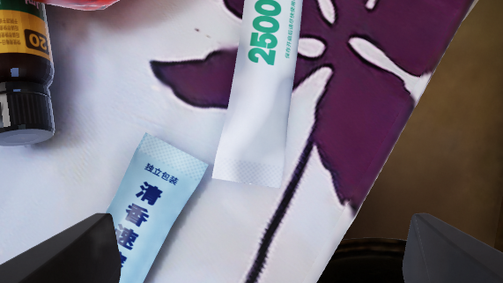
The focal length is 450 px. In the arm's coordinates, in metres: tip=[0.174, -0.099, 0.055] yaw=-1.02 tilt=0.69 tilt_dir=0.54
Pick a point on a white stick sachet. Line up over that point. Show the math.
White stick sachet: at (248, 107)
Where the gripper would land: (259, 235)
Gap right in the image ≈ -0.004 m
Gap up in the image ≈ 0.042 m
Image right, in the arm's axes = (cos(yaw), sin(yaw)) = (cos(-1.02), sin(-1.02)) = (0.523, -0.852)
Image up, in the arm's axes = (-sin(yaw), cos(yaw)) = (0.852, 0.523)
Move = gap right × image right + gap up × image up = -0.004 × (0.523, -0.852) + 0.042 × (0.852, 0.523) = (0.034, 0.025) m
New position = tip + move = (0.174, -0.099) + (0.034, 0.025) = (0.208, -0.074) m
Distance to move = √(0.034² + 0.025²) = 0.042 m
Lined up before the move (within 0.02 m)? 0.042 ≥ 0.02, so no
